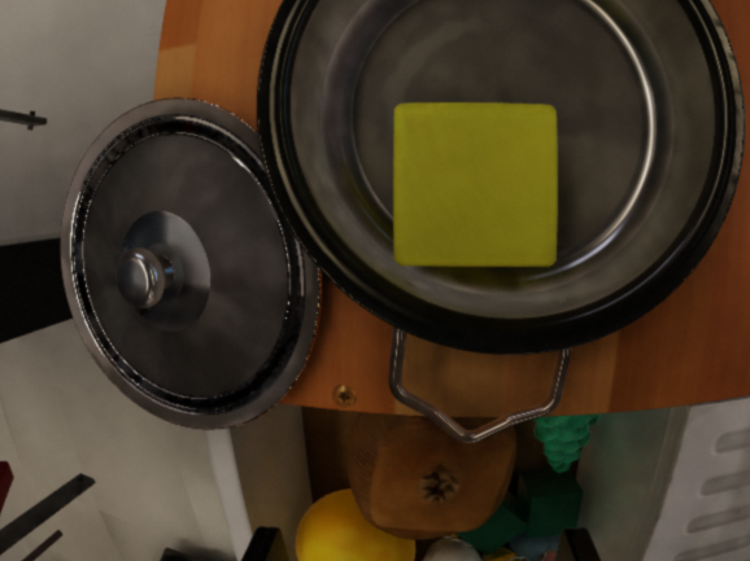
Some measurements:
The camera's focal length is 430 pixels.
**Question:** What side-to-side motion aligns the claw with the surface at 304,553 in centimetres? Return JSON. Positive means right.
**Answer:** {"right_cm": -5.6}

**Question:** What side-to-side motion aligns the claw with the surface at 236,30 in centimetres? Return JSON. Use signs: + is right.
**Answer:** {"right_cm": -5.3}

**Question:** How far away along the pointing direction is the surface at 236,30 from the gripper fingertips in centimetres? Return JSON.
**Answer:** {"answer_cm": 0.7}

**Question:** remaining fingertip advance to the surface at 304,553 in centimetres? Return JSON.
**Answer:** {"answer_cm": 3.8}

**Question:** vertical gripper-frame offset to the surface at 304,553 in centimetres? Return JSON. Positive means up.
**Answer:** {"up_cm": -6.0}

